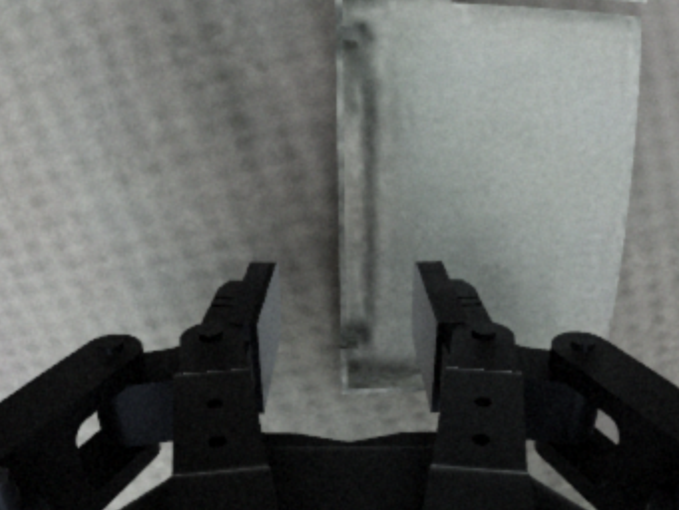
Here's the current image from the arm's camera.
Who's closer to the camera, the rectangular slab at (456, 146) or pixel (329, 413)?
The rectangular slab at (456, 146)
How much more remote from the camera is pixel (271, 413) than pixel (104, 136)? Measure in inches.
1.6 inches
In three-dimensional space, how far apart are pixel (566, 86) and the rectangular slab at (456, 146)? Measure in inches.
1.7 inches
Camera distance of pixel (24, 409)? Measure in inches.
3.5 inches
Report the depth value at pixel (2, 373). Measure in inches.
9.1 inches
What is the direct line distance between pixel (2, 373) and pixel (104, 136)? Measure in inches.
4.6 inches
